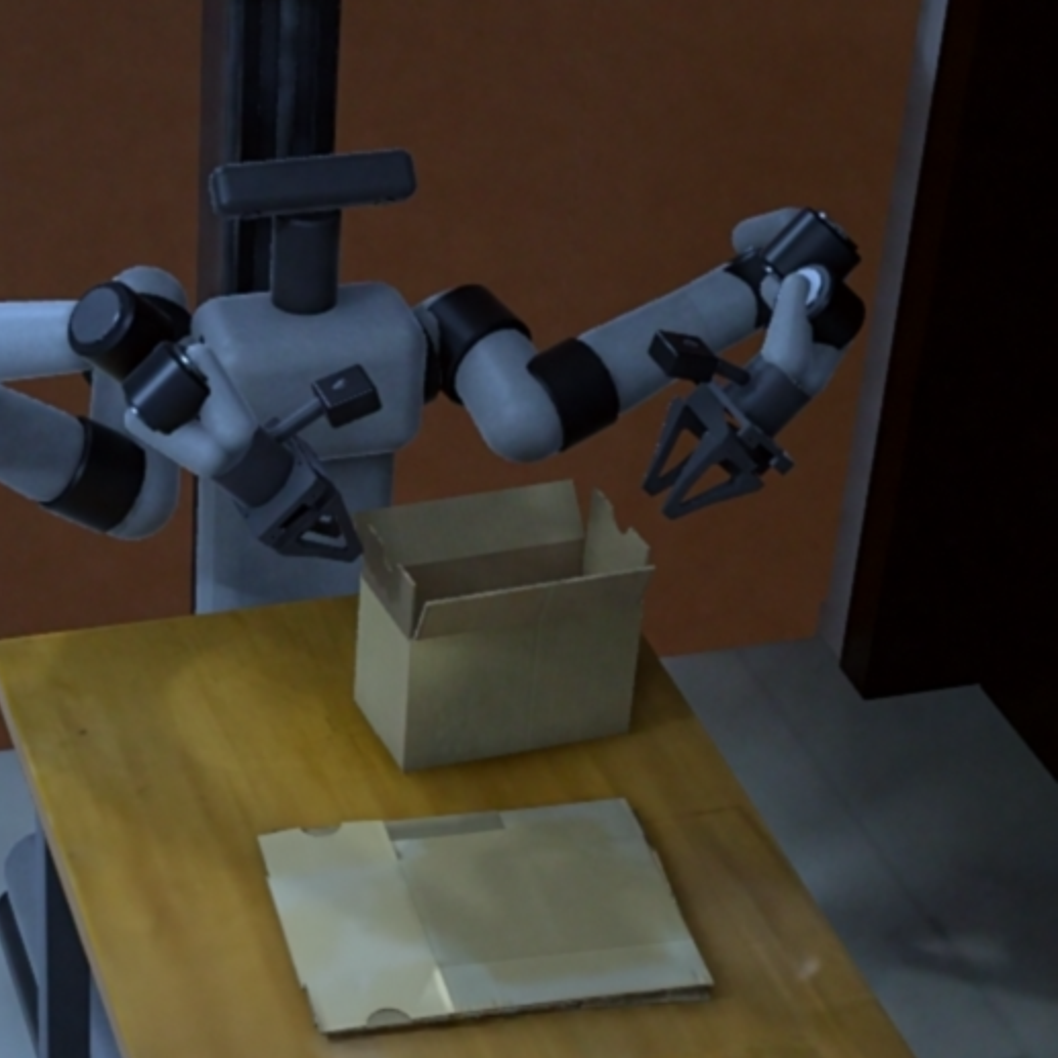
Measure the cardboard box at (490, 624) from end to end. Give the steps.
Real span: about 23.4 cm
Endpoints: (356, 645), (642, 602)
Span in the image = sqrt((642 - 356)^2 + (645 - 602)^2) = 289 px
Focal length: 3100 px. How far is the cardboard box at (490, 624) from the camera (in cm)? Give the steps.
Distance from the camera = focal length * real span / span in the image = 3100 * 23.4 / 289 = 251.0 cm
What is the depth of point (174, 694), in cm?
257.2
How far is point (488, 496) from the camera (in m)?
2.533
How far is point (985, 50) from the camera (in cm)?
341.3
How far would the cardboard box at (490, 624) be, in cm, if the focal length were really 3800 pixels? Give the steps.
Distance from the camera = focal length * real span / span in the image = 3800 * 23.4 / 289 = 307.7 cm
